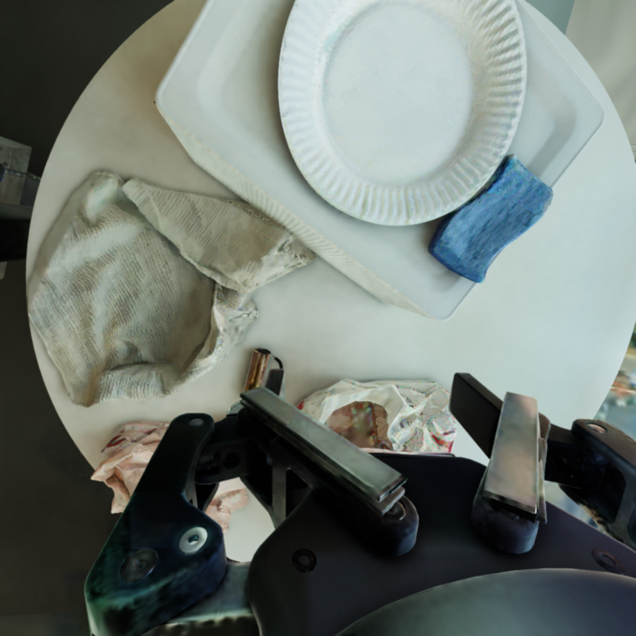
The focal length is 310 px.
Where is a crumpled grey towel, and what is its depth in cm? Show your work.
Pixel: (117, 294)
Edges: (60, 374), (219, 197)
Apparent size = √((219 − 60)² + (374 − 197)²) = 238 px
True size ≈ 33.8 cm
Depth = focal length × true size ÷ apparent size = 310 × 33.8 ÷ 238 = 44.0 cm
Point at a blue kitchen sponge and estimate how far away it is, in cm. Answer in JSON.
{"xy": [466, 240], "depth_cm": 31.0}
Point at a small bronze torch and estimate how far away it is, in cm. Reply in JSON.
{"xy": [254, 371], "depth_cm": 46.8}
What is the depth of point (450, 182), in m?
0.298
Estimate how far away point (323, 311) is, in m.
0.487
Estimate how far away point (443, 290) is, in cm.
33.3
